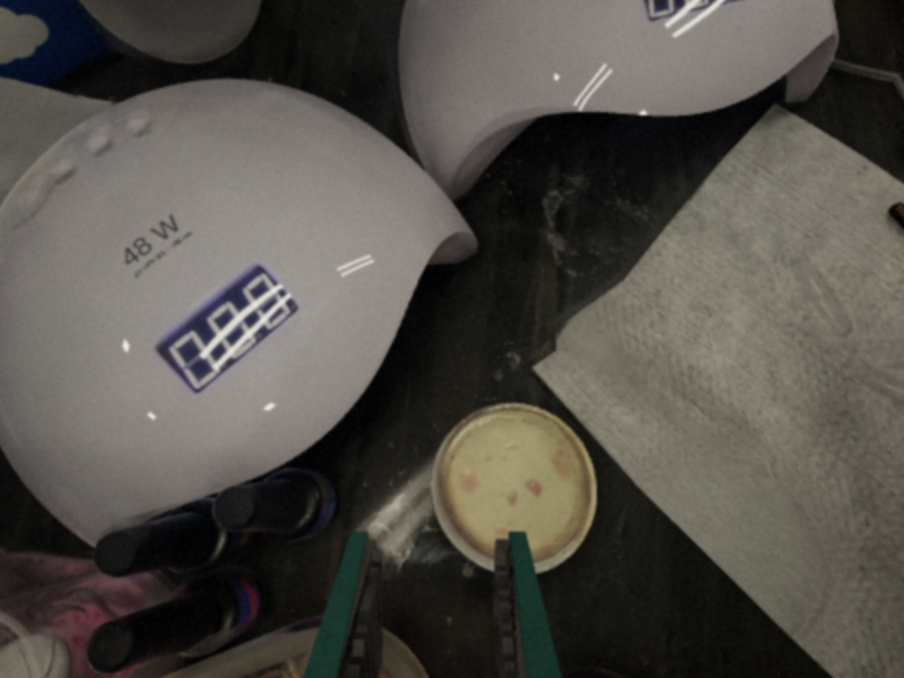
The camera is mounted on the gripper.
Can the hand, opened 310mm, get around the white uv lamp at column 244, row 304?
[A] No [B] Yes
[B] Yes
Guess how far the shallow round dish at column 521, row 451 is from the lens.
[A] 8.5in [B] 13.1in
[A] 8.5in
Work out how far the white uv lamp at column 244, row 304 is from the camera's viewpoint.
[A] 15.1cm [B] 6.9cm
[A] 15.1cm
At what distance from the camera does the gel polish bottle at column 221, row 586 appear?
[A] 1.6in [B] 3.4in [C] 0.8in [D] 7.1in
[D] 7.1in
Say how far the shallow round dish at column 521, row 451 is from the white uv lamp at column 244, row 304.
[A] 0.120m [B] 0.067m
[A] 0.120m
